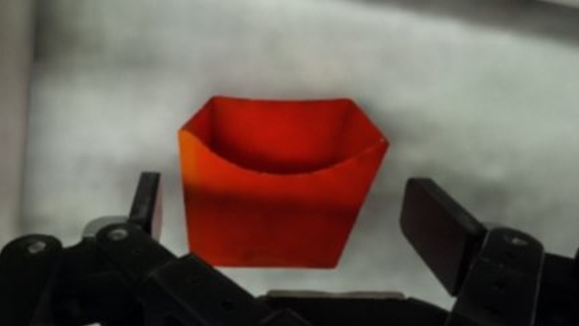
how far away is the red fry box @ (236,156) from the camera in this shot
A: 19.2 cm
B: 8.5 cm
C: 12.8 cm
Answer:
A: 19.2 cm
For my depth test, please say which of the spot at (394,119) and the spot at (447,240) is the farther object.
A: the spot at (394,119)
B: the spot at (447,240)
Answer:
A: the spot at (394,119)
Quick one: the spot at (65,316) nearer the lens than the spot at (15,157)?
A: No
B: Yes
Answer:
B: Yes
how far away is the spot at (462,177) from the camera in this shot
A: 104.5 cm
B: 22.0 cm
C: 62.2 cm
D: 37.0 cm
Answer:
B: 22.0 cm
